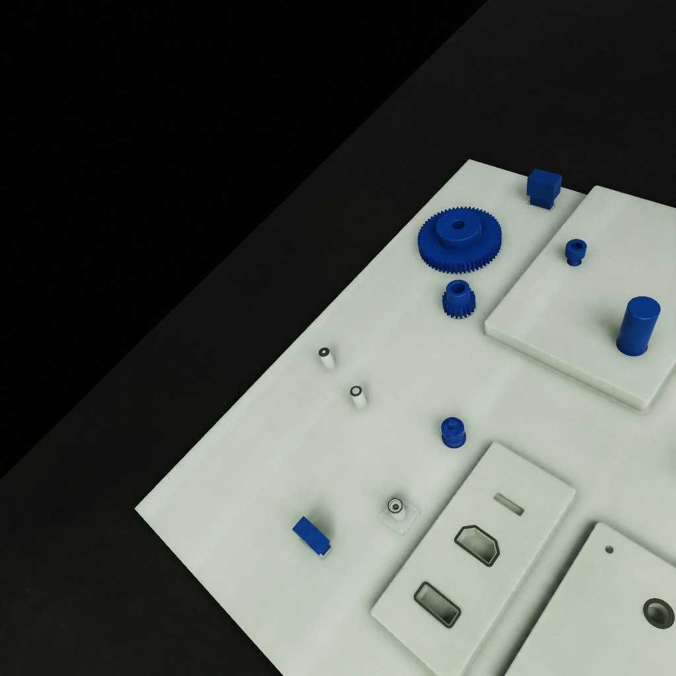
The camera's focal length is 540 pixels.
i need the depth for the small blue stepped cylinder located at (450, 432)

12.5 inches.

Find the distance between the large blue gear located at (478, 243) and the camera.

Depth: 15.8 inches.

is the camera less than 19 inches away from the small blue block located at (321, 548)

Yep

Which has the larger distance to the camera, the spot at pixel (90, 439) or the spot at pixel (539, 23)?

I think the spot at pixel (539, 23).

